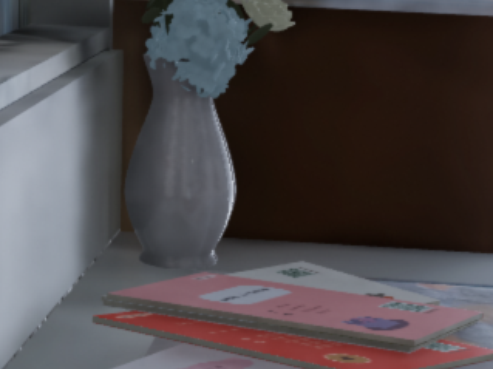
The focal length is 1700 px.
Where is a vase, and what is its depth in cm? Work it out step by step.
Pixel: (169, 193)
Opposite edges: (131, 157), (234, 172)
Apparent span = √((234 - 131)² + (172 - 157)²) = 104 px
True span ≈ 8.9 cm
Distance = focal length × true span / apparent span = 1700 × 8.9 / 104 = 145.5 cm
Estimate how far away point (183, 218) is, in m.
1.441
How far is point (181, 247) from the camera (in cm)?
145.9
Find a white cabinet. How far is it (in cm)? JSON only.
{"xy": [40, 230], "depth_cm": 126.1}
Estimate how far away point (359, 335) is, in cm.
117.2
